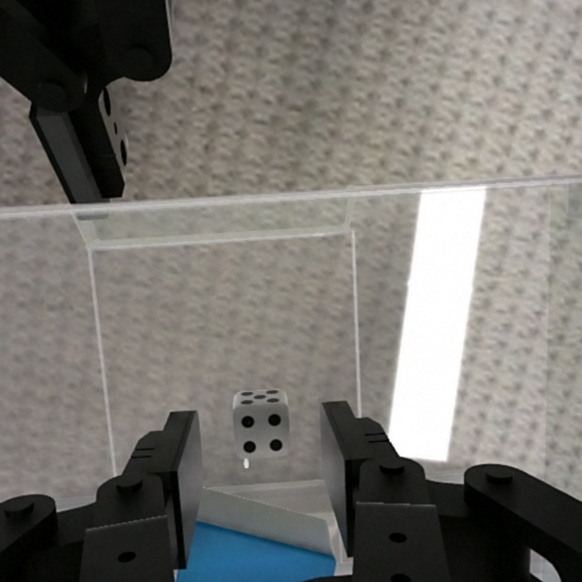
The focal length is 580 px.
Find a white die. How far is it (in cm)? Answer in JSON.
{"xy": [269, 418], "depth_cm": 16.1}
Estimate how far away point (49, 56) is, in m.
0.107
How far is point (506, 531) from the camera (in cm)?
9.7
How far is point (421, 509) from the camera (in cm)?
8.8
